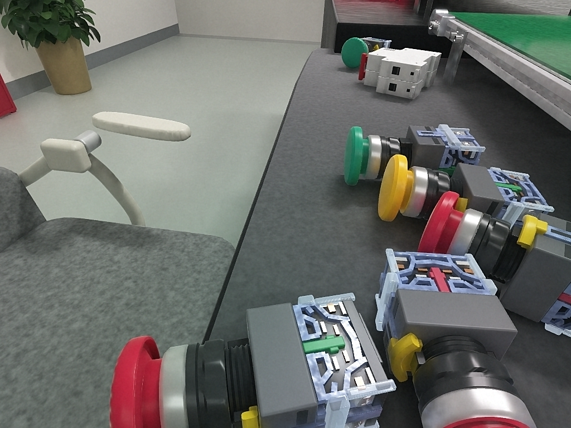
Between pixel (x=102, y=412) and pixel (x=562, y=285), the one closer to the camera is pixel (x=562, y=285).
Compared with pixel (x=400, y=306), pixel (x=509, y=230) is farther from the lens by 33 mm.
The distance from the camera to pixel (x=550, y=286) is 137 mm.
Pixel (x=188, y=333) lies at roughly 453 mm from the camera.
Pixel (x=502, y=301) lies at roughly 152 mm from the camera.
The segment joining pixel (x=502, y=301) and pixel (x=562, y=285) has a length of 25 mm.
